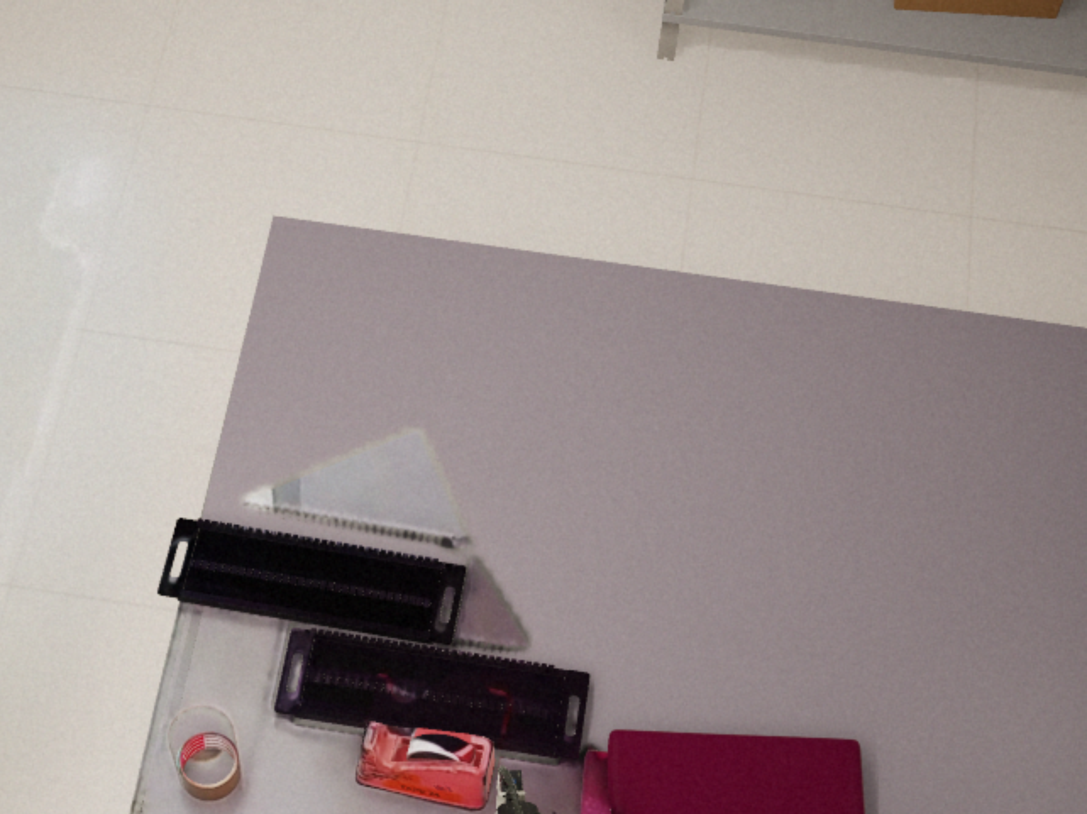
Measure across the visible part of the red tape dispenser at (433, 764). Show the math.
Physical span ≈ 19.6 cm
Opposite edges: (360, 749), (492, 776)
Apparent span = √((492 - 360)² + (776 - 749)²) = 135 px
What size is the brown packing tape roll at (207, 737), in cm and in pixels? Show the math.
Physical span ≈ 10.1 cm
Opposite edges: (209, 731), (209, 800)
Apparent span = 800 - 731 = 69 px
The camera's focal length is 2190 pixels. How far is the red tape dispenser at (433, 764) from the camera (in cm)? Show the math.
Depth = focal length · physical span / apparent span = 2190 · 19.6 / 135 = 318.0 cm
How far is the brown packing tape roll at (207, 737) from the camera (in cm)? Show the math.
Depth = focal length · physical span / apparent span = 2190 · 10.1 / 69 = 320.6 cm
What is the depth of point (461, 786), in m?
3.180
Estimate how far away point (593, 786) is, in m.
3.222
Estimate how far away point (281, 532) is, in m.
3.409
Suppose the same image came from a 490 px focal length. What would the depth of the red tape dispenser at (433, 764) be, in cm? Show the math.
Depth = focal length · physical span / apparent span = 490 · 19.6 / 135 = 71.1 cm
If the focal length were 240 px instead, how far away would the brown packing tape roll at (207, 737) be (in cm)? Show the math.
Depth = focal length · physical span / apparent span = 240 · 10.1 / 69 = 35.1 cm
